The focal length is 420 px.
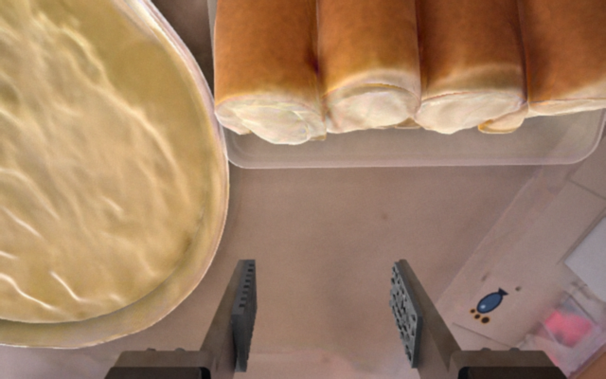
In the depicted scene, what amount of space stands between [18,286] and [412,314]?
26.9cm

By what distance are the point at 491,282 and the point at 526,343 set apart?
0.297 meters

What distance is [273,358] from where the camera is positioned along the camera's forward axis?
335mm

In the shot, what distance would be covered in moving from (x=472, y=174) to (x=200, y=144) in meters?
0.174

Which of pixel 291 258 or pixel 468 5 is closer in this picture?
pixel 468 5

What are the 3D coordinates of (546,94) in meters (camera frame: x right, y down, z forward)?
(0.112, -0.044, 0.193)

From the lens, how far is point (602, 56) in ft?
0.586

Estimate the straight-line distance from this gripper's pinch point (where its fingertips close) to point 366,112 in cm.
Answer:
8.4

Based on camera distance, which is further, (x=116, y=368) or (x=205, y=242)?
(x=205, y=242)

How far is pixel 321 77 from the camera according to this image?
198 mm

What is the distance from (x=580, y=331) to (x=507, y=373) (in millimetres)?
1515

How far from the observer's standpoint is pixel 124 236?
0.886ft

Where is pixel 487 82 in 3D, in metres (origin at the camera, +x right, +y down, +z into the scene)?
(0.080, -0.047, 0.184)

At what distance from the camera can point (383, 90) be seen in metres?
0.185

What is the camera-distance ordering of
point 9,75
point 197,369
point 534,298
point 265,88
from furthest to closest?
point 534,298 > point 9,75 > point 265,88 > point 197,369

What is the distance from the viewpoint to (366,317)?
0.320m

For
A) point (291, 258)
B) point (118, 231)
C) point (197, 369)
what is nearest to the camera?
point (197, 369)

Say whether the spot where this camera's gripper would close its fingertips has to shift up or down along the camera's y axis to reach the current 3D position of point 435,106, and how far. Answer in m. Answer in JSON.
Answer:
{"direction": "up", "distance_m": 0.081}

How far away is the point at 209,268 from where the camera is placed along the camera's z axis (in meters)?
0.301

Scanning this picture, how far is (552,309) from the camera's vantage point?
144.4cm

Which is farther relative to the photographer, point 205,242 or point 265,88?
point 205,242

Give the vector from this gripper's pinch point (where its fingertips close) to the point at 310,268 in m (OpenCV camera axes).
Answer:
(-0.003, 0.016, 0.121)

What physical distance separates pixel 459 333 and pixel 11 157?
1.525m

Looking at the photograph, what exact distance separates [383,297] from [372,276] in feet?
0.067

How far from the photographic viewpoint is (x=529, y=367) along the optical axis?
108mm

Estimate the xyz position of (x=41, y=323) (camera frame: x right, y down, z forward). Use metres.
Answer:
(-0.193, 0.099, 0.310)

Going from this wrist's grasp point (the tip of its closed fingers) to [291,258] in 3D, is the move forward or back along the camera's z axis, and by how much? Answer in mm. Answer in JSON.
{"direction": "forward", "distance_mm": 118}
